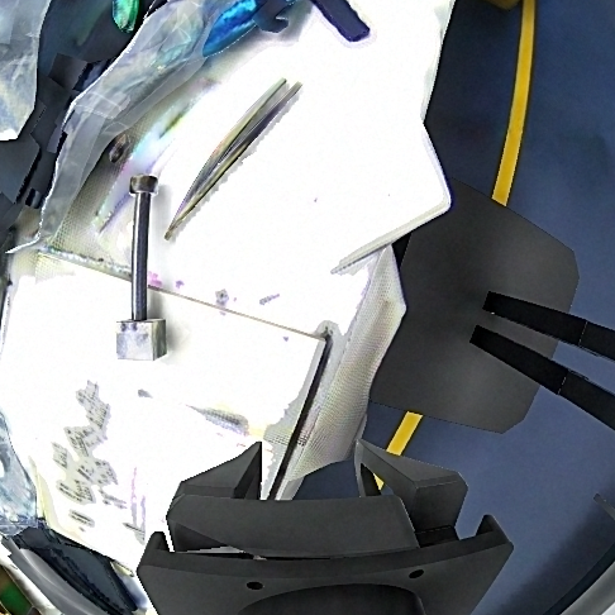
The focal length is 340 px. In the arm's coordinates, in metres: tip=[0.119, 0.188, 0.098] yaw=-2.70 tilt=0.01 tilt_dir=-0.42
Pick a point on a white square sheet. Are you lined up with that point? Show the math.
White square sheet: pixel (384, 184)
Where the gripper would land: (303, 396)
Offset right in the picture ≈ 0.055 m
Offset up in the picture ≈ 0.149 m
Picture right, in the arm's axes = (cos(yaw), sin(yaw)) = (cos(-2.70), sin(-2.70)) = (-0.904, -0.427)
Picture up, in the arm's axes = (-sin(yaw), cos(yaw)) = (0.427, -0.904)
Move = offset right * picture right + offset up * picture up = 0.055 * (-0.904, -0.427) + 0.149 * (0.427, -0.904) = (0.014, -0.158) m
Goal = tip + move = (0.119, 0.188) + (0.014, -0.158) = (0.133, 0.030) m
Distance to move = sqrt(0.014^2 + (-0.158)^2) = 0.159 m
Lined up (within 0.02 m)? 0.159 >= 0.02, so no
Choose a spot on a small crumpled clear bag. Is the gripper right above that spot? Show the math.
Small crumpled clear bag: pixel (10, 494)
Where the gripper would land: (303, 396)
Offset right in the picture ≈ -0.320 m
Offset up in the picture ≈ -0.142 m
Picture right, in the arm's axes = (cos(yaw), sin(yaw)) = (cos(-2.70), sin(-2.70)) = (-0.904, -0.427)
Picture up, in the arm's axes = (-sin(yaw), cos(yaw)) = (0.427, -0.904)
Move = offset right * picture right + offset up * picture up = -0.320 * (-0.904, -0.427) + (-0.142) * (0.427, -0.904) = (0.229, 0.265) m
Goal = tip + move = (0.119, 0.188) + (0.229, 0.265) = (0.348, 0.453) m
Distance to move = sqrt(0.229^2 + 0.265^2) = 0.350 m
Lined up (within 0.02 m)? 0.350 >= 0.02, so no
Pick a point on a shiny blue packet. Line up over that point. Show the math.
Shiny blue packet: pixel (243, 20)
Where the gripper would land: (303, 396)
Offset right in the picture ≈ -0.041 m
Offset up in the picture ≈ 0.271 m
Picture right, in the arm's axes = (cos(yaw), sin(yaw)) = (cos(-2.70), sin(-2.70)) = (-0.904, -0.427)
Picture up, in the arm's axes = (-sin(yaw), cos(yaw)) = (0.427, -0.904)
Move = offset right * picture right + offset up * picture up = -0.041 * (-0.904, -0.427) + 0.271 * (0.427, -0.904) = (0.153, -0.227) m
Goal = tip + move = (0.119, 0.188) + (0.153, -0.227) = (0.272, -0.039) m
Distance to move = sqrt(0.153^2 + (-0.227)^2) = 0.274 m
Lined up already (within 0.02 m)? 0.274 >= 0.02, so no
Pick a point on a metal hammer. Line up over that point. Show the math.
Metal hammer: pixel (136, 337)
Where the gripper would land: (303, 396)
Offset right in the picture ≈ -0.107 m
Offset up in the picture ≈ 0.050 m
Picture right, in the arm's axes = (cos(yaw), sin(yaw)) = (cos(-2.70), sin(-2.70)) = (-0.904, -0.427)
Picture up, in the arm's axes = (-sin(yaw), cos(yaw)) = (0.427, -0.904)
Move = offset right * picture right + offset up * picture up = -0.107 * (-0.904, -0.427) + 0.050 * (0.427, -0.904) = (0.118, 0.000) m
Goal = tip + move = (0.119, 0.188) + (0.118, 0.000) = (0.237, 0.188) m
Distance to move = sqrt(0.118^2 + 0.000^2) = 0.118 m
Lined up already (within 0.02 m)? 0.118 >= 0.02, so no
